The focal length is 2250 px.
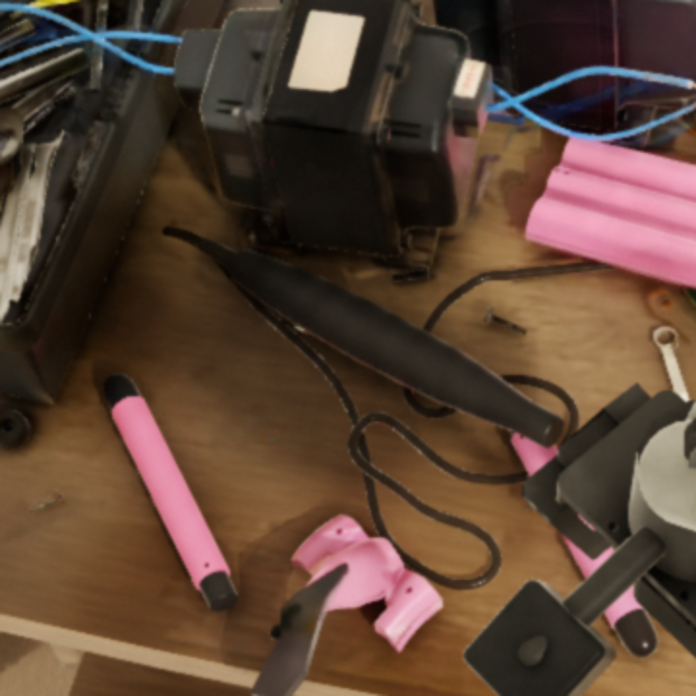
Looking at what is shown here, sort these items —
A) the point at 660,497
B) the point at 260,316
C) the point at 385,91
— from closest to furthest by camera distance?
the point at 660,497
the point at 385,91
the point at 260,316

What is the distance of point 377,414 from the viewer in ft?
3.892

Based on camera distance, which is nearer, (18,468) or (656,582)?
(656,582)

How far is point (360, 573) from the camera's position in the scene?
3.661ft

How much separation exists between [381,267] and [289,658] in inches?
9.98

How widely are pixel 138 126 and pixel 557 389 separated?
0.277 m

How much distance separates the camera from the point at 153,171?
1.300 meters

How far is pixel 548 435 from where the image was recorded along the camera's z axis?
1137 mm

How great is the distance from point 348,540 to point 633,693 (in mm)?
164

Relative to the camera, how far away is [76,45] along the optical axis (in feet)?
4.318

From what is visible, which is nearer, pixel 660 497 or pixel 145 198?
pixel 660 497

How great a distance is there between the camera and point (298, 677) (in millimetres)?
1092

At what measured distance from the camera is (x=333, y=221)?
1.221 metres

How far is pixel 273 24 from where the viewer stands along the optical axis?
47.27 inches

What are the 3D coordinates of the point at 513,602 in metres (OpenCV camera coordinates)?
(0.063, 0.096, 0.848)

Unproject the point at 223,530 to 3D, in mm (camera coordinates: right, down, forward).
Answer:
(-65, 95, 1175)

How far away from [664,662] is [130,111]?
0.407 m

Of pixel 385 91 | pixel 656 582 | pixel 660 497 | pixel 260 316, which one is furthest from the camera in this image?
pixel 260 316

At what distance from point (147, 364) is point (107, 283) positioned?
0.060 meters

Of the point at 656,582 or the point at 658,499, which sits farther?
the point at 656,582

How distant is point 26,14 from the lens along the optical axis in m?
1.280

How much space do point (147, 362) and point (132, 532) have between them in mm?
103

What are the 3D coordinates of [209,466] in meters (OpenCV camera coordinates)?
(-0.073, 0.063, 1.196)
